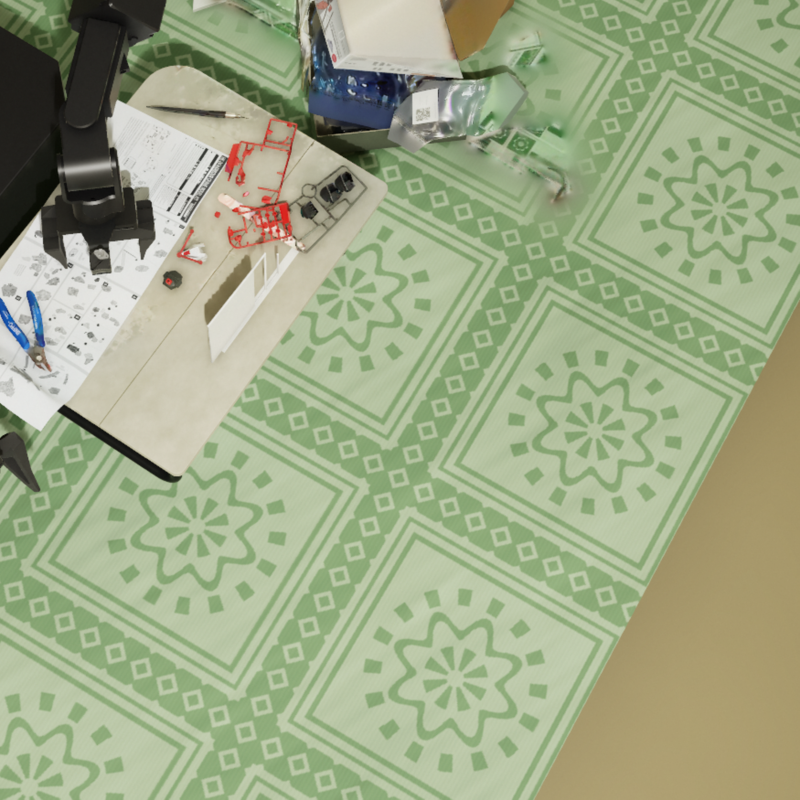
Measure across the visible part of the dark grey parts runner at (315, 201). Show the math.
Real size ≈ 7.2 cm
Endpoints: (301, 187), (337, 222)
Size in pixels = √((337 − 301)² + (222 − 187)²) = 50 px
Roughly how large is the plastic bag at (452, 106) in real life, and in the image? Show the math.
Real size ≈ 21.1 cm
Endpoints: (391, 123), (524, 88)
Size in pixels = √((524 − 391)² + (123 − 88)²) = 138 px
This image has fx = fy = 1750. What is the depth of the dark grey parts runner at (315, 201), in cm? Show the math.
Distance from the camera = focal length × real size ÷ size in pixels = 1750 × 7.2 ÷ 50 = 252.0 cm
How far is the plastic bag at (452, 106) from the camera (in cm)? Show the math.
Distance from the camera = focal length × real size ÷ size in pixels = 1750 × 21.1 ÷ 138 = 267.6 cm
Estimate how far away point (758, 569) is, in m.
2.484
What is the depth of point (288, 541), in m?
2.475
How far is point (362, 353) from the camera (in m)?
2.585
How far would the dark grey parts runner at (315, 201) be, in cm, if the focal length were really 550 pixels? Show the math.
Distance from the camera = focal length × real size ÷ size in pixels = 550 × 7.2 ÷ 50 = 79.2 cm
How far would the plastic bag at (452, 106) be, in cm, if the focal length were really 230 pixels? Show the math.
Distance from the camera = focal length × real size ÷ size in pixels = 230 × 21.1 ÷ 138 = 35.2 cm
